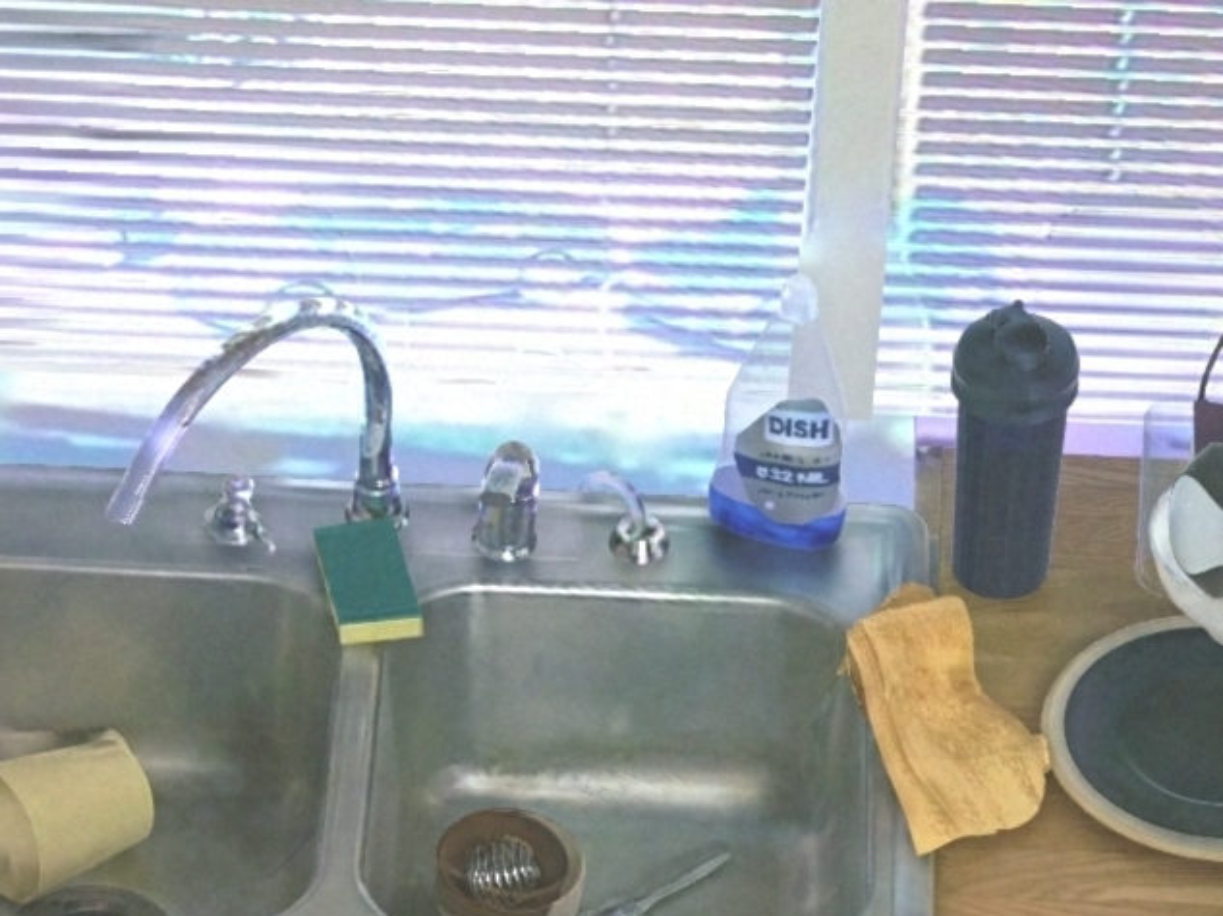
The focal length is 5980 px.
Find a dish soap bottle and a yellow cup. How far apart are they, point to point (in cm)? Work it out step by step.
Dish soap bottle: pixel (775, 478), depth ≈ 440.6 cm
Yellow cup: pixel (95, 787), depth ≈ 438.9 cm
Gap across the image ≈ 54.9 cm
Depth gap = 440.6 - 438.9 = 1.7 cm
Distance = √(gap across the image² + depth gap²) = √(54.9² + 1.7²) = 54.9 cm
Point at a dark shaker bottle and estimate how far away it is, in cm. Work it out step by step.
Location: (999, 470)
Edge pixels: (954, 500), (1056, 505)
Size in the image = √((1056 - 954)² + (505 - 500)²) = 102 px
Physical size ≈ 7.5 cm
Depth = focal length · physical size / size in the image = 5980 · 7.5 / 102 = 439.7 cm
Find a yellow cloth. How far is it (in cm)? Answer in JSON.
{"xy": [926, 754], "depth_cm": 422.3}
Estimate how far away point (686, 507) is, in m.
4.482
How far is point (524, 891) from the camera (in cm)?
439.8
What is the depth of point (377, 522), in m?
4.422
